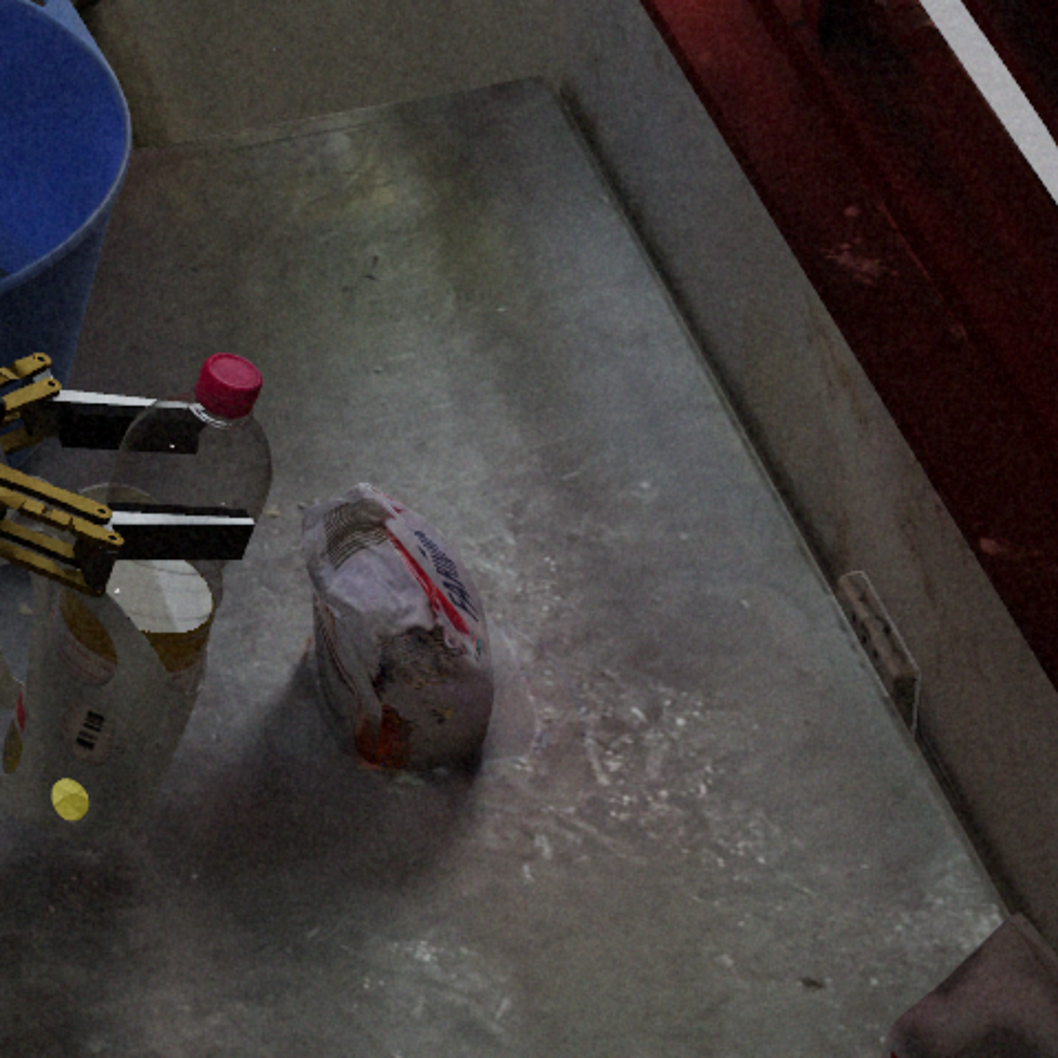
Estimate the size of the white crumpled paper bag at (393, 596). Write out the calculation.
True span ≈ 14.2 cm
Endpoints: (376, 489), (422, 771)
Span in the image = sqrt((422 - 376)^2 + (771 - 489)^2) = 286 px
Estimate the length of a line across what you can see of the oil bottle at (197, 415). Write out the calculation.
True span ≈ 6.5 cm
Endpoints: (187, 506), (204, 363)
Span in the image = sqrt((204 - 187)^2 + (506 - 363)^2) = 144 px
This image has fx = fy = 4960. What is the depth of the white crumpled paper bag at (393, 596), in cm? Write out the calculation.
Depth = focal length * true span / span in the image = 4960 * 14.2 / 286 = 246.3 cm
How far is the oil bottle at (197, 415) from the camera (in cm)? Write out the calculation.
Depth = focal length * true span / span in the image = 4960 * 6.5 / 144 = 223.9 cm
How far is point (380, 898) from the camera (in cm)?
239.6
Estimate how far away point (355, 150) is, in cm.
282.5
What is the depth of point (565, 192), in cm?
280.0
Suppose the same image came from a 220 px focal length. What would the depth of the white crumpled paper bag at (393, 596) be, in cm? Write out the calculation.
Depth = focal length * true span / span in the image = 220 * 14.2 / 286 = 10.9 cm
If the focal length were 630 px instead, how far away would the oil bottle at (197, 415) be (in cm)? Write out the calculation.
Depth = focal length * true span / span in the image = 630 * 6.5 / 144 = 28.4 cm
